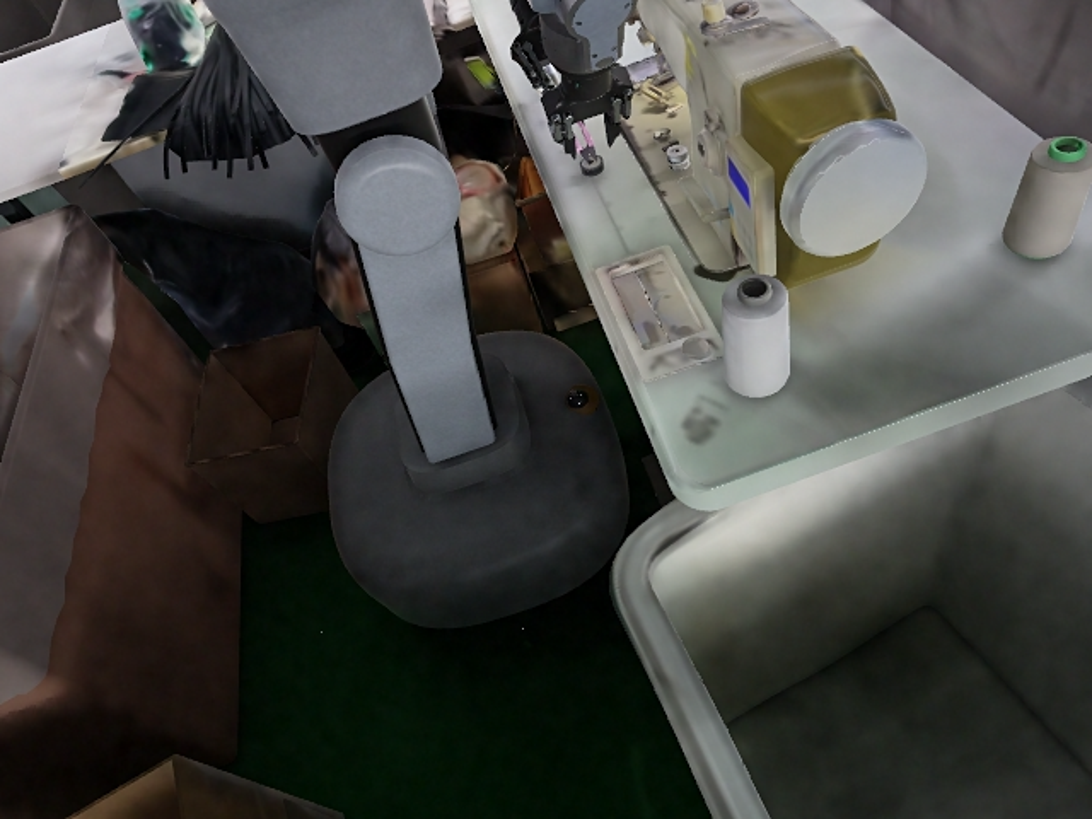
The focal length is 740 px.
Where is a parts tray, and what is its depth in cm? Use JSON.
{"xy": [683, 340], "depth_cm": 76.8}
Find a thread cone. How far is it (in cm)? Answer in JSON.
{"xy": [751, 359], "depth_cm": 66.3}
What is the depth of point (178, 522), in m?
1.437
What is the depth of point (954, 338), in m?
0.694
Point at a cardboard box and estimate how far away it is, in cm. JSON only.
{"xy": [294, 391], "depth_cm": 180.2}
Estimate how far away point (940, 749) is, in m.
1.136
